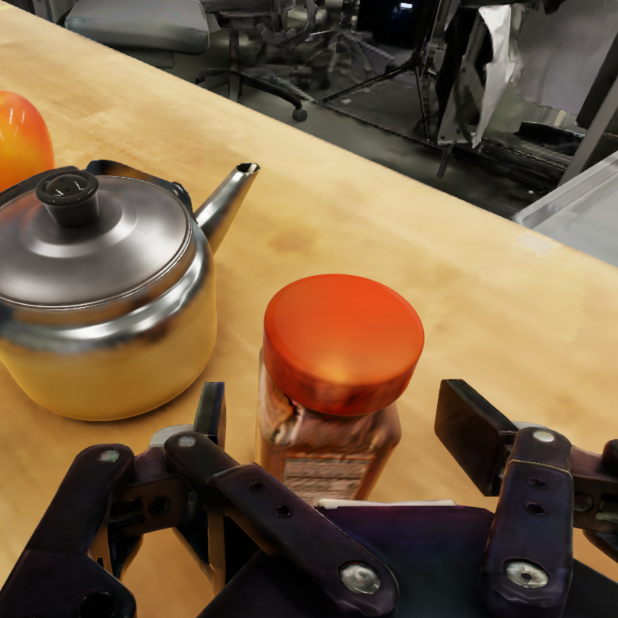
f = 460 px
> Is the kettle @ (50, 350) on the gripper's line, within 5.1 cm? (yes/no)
no
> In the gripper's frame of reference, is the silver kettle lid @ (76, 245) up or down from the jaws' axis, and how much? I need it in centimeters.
5.0 cm up
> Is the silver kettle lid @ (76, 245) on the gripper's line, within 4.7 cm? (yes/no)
no
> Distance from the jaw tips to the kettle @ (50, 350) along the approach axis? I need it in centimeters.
1.5 cm
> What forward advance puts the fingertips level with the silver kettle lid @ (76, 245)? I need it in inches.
1.3 in
